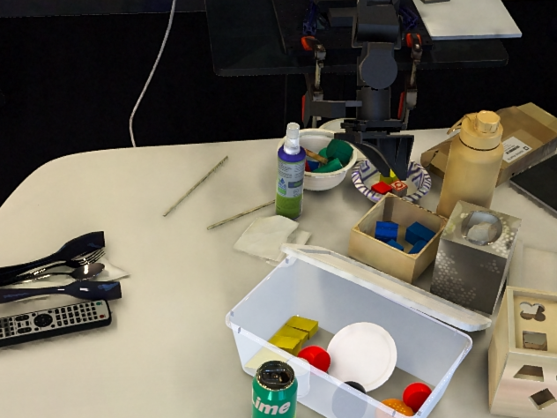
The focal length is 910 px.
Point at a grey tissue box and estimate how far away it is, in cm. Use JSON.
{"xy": [481, 257], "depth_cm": 146.1}
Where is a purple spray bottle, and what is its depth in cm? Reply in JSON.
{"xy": [287, 172], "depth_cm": 160.0}
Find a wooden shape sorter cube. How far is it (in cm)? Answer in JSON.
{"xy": [511, 371], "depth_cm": 131.2}
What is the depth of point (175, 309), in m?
1.505
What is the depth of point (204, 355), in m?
1.437
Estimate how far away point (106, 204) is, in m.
1.686
